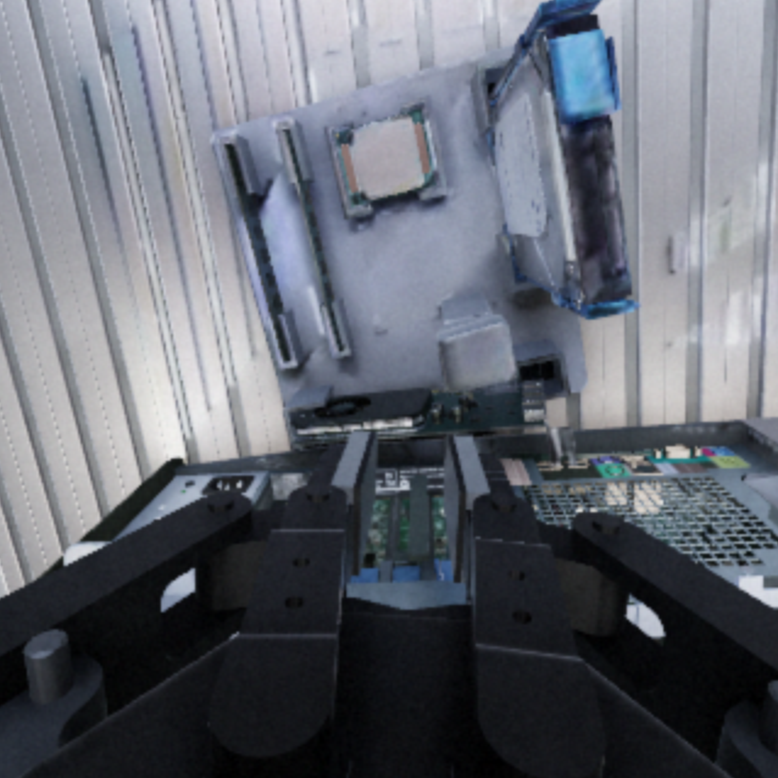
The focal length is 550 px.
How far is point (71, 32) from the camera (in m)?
0.346
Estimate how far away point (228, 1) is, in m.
0.341
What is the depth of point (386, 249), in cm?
36.0
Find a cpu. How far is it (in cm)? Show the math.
Position in the image: (401, 157)
Opposite edges: (344, 168), (428, 147)
Apparent size = sqrt((428 - 344)**2 + (168 - 147)**2) = 87 px
Real size ~ 5.3 cm
Depth = focal length * real size / apparent size = 550 * 5.3 / 87 = 33.5 cm
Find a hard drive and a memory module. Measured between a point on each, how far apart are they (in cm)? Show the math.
Hard drive: pixel (576, 149), depth ~ 19.5 cm
Memory module: pixel (328, 306), depth ~ 34.4 cm
Offset in the image plane ~ 10.9 cm
Depth offset = 34.4 - 19.5 = 14.9 cm
Distance = sqrt(offset in the image plane**2 + depth offset**2) = sqrt(10.9**2 + 14.9**2) = 18.5 cm
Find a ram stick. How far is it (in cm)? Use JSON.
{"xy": [247, 201], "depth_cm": 34.1}
